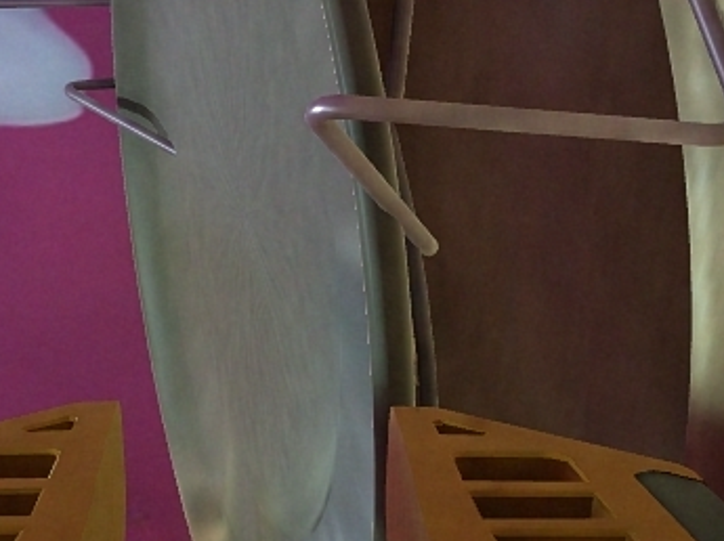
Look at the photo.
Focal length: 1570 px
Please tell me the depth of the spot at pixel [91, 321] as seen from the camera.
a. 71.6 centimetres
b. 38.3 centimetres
b
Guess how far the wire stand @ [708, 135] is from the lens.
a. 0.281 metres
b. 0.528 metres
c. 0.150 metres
c
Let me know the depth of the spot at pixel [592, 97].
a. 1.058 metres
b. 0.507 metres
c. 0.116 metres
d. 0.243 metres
d
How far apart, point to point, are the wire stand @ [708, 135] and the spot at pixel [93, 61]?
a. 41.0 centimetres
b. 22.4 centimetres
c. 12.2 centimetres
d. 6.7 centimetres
b
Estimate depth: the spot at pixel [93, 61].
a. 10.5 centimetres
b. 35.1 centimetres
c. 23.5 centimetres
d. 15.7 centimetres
b
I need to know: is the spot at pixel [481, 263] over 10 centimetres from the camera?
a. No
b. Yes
b
